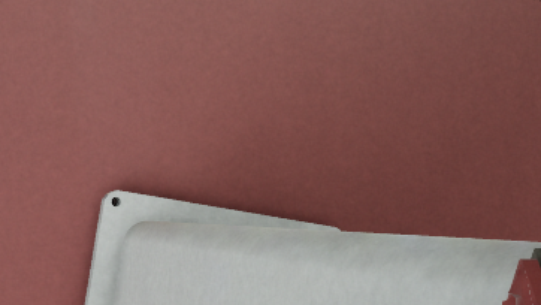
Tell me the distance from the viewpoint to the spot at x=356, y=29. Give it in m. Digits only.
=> 0.800
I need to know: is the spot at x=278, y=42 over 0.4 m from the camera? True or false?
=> True.
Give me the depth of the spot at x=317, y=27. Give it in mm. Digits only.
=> 790
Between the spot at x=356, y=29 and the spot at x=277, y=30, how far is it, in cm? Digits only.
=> 6.2
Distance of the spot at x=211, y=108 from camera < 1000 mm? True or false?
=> True.
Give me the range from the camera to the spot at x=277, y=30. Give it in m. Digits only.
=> 0.780
